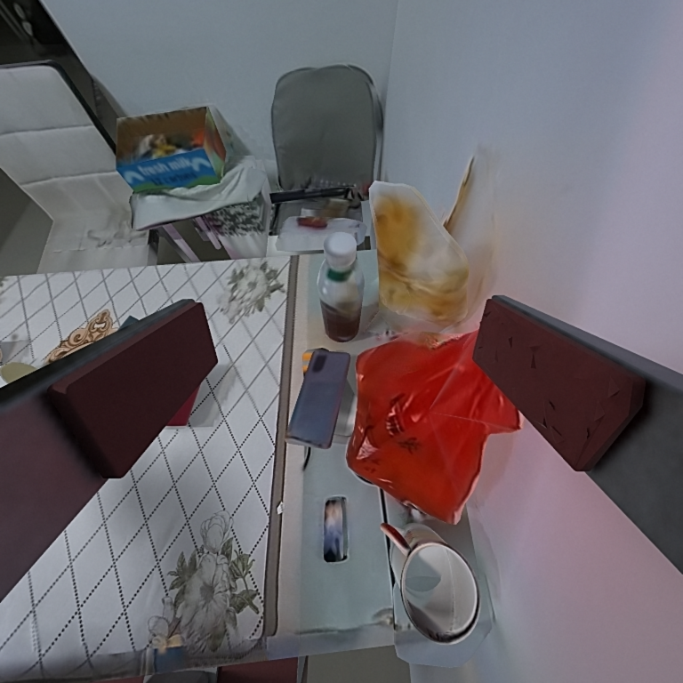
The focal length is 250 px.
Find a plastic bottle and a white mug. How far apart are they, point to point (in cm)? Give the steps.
Plastic bottle: at (333, 288), depth ≈ 35.7 cm
White mug: at (456, 620), depth ≈ 29.7 cm
Difference in the image plane ≈ 43.0 cm
Depth difference = 35.7 − 29.7 = 6.0 cm
Distance = √(difference in the image plane² + depth difference²) = √(43.0² + 6.0²) = 43.4 cm
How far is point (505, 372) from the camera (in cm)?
6.7
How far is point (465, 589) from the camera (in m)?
0.31
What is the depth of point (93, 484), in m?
0.04
